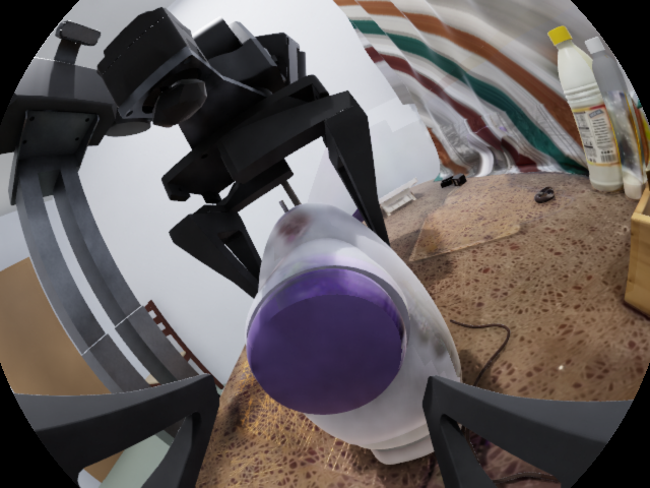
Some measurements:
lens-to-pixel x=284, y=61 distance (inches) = 10.4
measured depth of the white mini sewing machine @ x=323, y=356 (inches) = 2.4
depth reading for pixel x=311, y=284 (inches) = 2.4
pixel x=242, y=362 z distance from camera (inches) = 15.5
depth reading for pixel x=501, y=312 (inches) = 7.5
